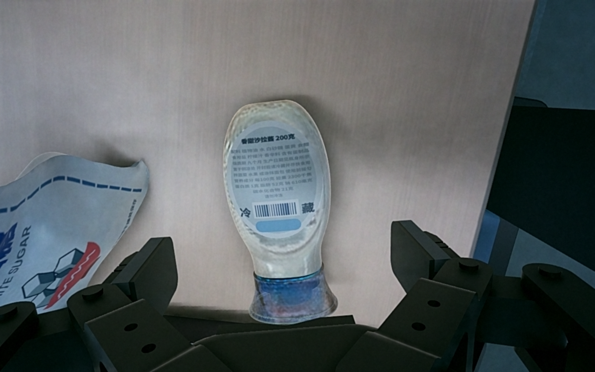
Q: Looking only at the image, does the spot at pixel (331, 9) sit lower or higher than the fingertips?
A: The spot at pixel (331, 9) is higher in the image.
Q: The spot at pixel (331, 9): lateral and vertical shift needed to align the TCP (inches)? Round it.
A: I'd say 1 inch right and 5 inches up.
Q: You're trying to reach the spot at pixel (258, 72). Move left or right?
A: It's left for the spot at pixel (258, 72).
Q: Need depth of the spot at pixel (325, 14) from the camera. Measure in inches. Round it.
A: Approximately 10 inches.
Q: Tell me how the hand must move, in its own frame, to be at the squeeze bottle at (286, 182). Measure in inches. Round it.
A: The fingertips need to go 0 inches right, 0 inches up and 3 inches forward.
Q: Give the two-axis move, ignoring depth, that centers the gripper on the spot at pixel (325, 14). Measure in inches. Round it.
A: 1 inch right and 4 inches up should do it.
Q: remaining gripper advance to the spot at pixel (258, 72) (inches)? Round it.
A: About 5 inches along the axis.
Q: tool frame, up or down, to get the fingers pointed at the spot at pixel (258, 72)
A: For pointing at the spot at pixel (258, 72), the required vertical shift in the gripper's own frame is up.
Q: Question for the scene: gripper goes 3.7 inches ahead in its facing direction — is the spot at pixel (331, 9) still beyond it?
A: yes
